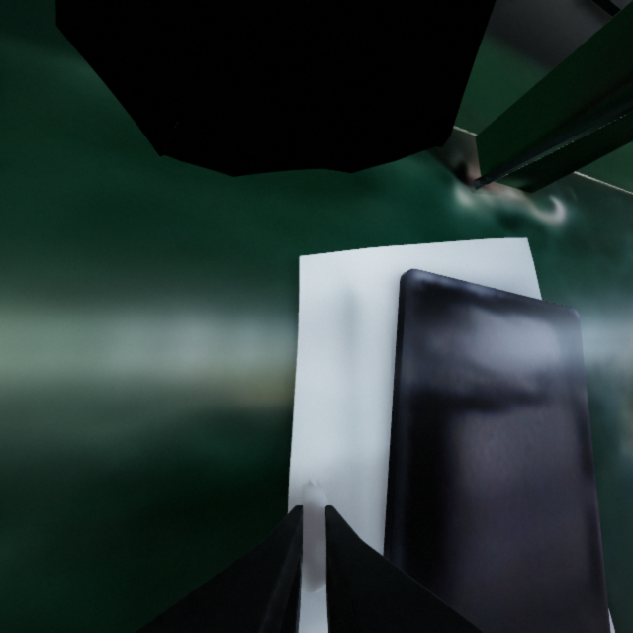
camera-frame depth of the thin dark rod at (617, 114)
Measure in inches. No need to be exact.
5 inches
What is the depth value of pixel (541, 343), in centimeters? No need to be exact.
16 centimeters
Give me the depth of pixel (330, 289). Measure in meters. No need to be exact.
0.12 meters
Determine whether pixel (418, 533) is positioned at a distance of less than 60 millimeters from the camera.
Nope
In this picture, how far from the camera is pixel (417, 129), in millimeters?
15 millimeters
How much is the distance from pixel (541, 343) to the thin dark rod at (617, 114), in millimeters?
123 millimeters
